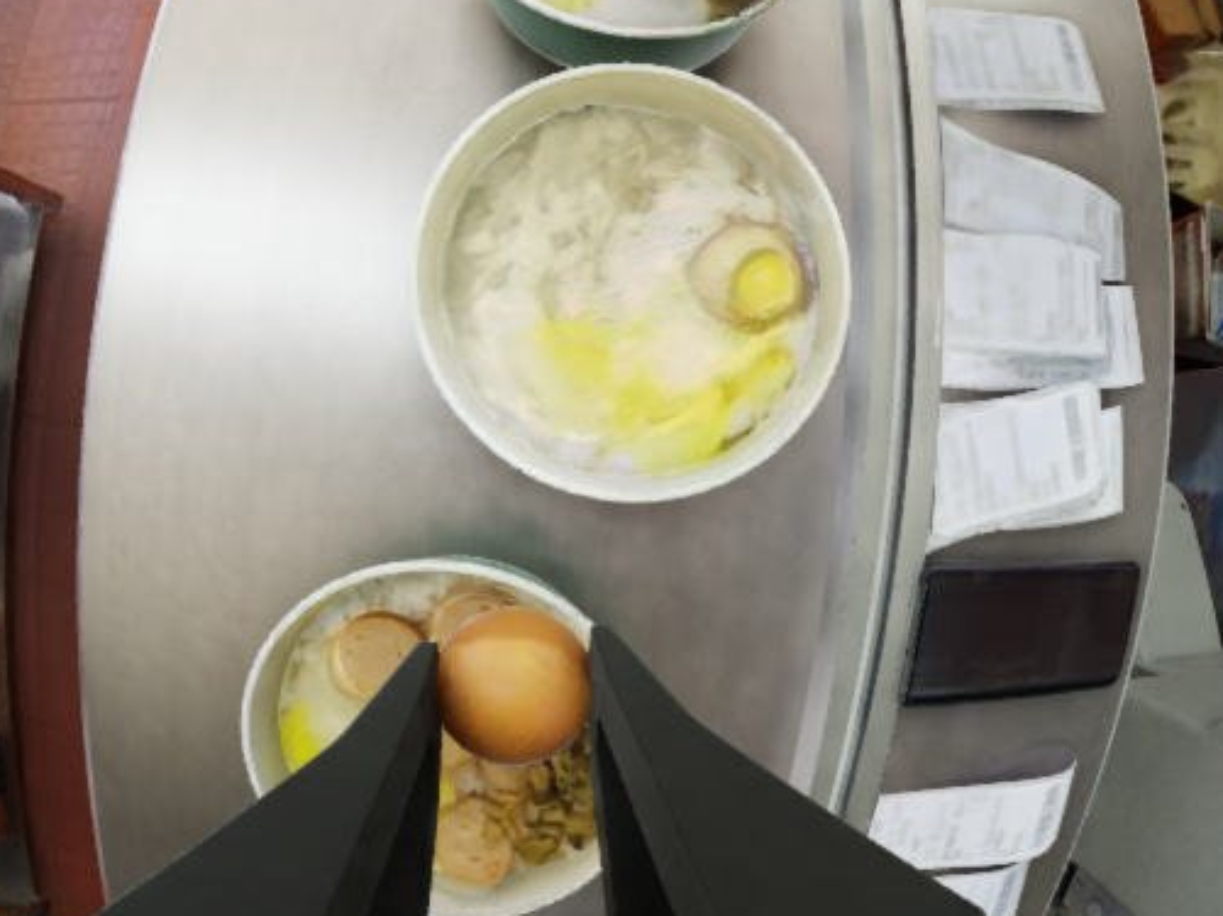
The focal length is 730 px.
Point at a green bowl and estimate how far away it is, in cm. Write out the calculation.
Location: (772, 140)
Opposite edges: (472, 124), (788, 440)
Size in pixels = √((788 − 472)² + (440 − 124)²) = 447 px
Real size ≈ 16.5 cm
Distance = focal length × real size / size in pixels = 730 × 16.5 / 447 = 26.9 cm
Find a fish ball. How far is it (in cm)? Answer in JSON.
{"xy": [521, 716], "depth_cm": 9.6}
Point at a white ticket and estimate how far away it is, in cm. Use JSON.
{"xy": [987, 177], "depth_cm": 31.0}
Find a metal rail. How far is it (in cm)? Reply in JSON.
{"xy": [894, 269], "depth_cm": 29.6}
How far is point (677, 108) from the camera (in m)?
0.274
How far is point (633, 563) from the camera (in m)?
0.317
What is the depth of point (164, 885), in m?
0.045
